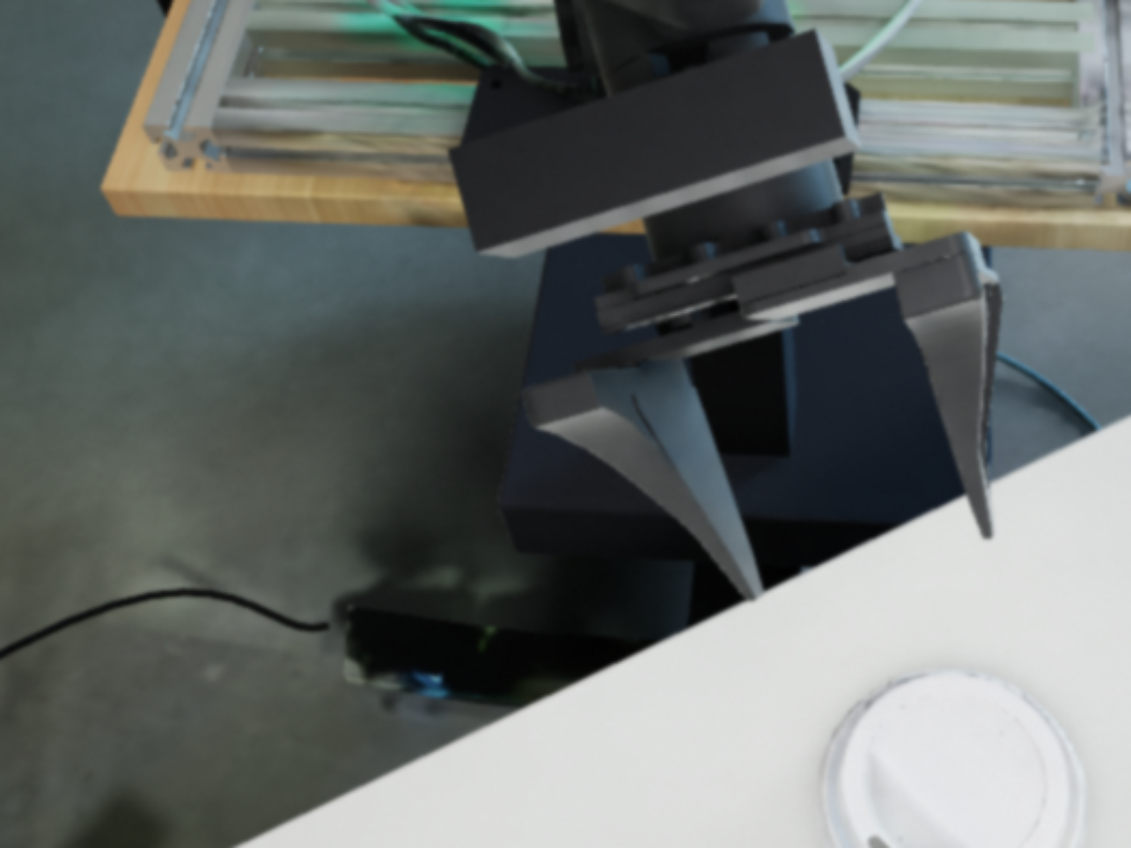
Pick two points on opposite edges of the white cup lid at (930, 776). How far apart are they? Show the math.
Physical size: about 9.0 cm
Edges: (818, 776), (1083, 776)
Apparent size = 1083 - 818 = 265 px
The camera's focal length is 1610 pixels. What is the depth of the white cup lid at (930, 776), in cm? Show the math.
Depth = focal length * physical size / apparent size = 1610 * 9.0 / 265 = 54.7 cm
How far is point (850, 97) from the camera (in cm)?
83.1
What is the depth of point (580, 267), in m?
1.584
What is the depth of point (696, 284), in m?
0.419
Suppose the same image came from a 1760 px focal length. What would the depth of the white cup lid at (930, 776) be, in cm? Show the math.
Depth = focal length * physical size / apparent size = 1760 * 9.0 / 265 = 59.8 cm
